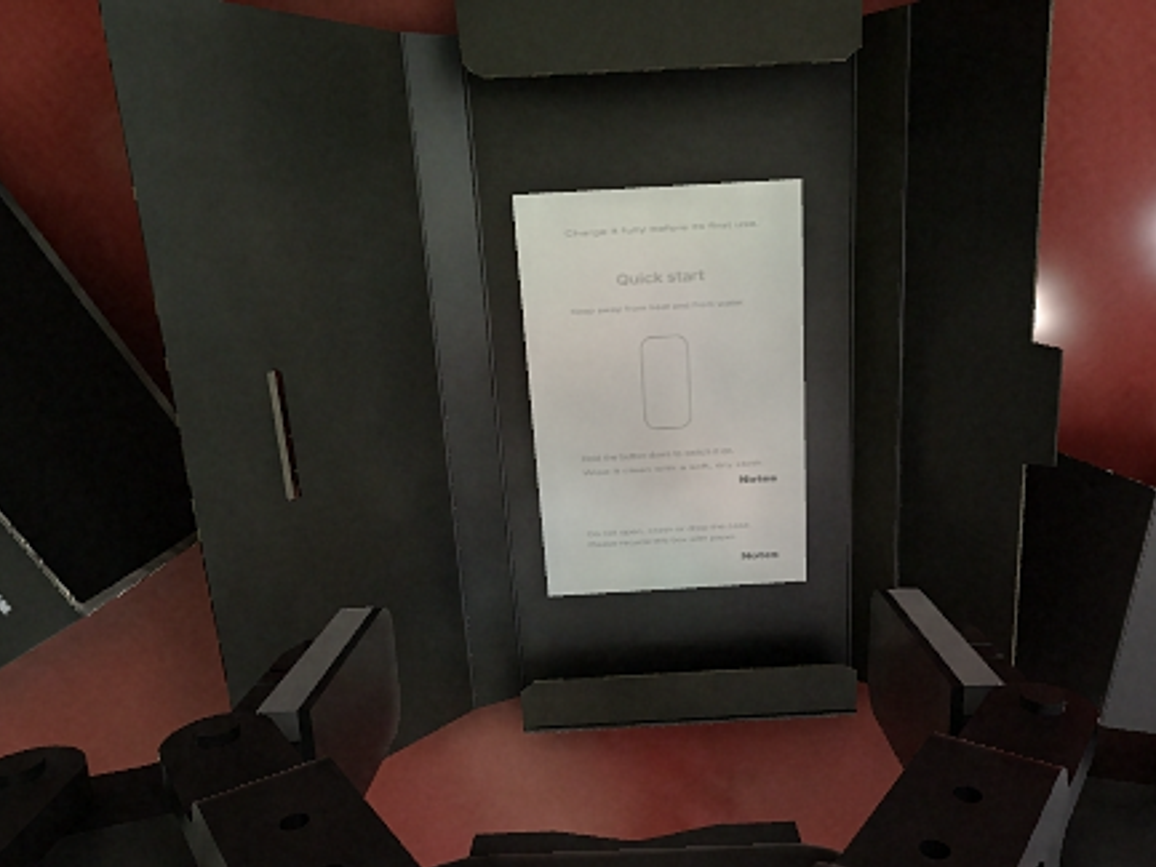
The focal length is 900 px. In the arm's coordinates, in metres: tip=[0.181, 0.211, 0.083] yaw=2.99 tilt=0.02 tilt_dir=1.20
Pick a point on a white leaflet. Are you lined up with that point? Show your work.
White leaflet: pixel (658, 444)
Spot straight below the gripper: (632, 499)
Gap right in the picture ~ 0.007 m
Gap up in the picture ~ 0.014 m
Picture right, in the arm's axes = (cos(yaw), sin(yaw)) = (cos(2.99), sin(2.99)) = (-0.989, 0.151)
Picture up, in the arm's axes = (-sin(yaw), cos(yaw)) = (-0.151, -0.989)
Move = gap right * picture right + gap up * picture up = 0.007 * (-0.989, 0.151) + 0.014 * (-0.151, -0.989) = (-0.009, -0.013) m
Goal = tip + move = (0.181, 0.211) + (-0.009, -0.013) = (0.172, 0.198) m
Distance to move = sqrt((-0.009)**2 + (-0.013)**2) = 0.016 m
Lined up (within 0.02 m)? 0.016 < 0.02, so yes
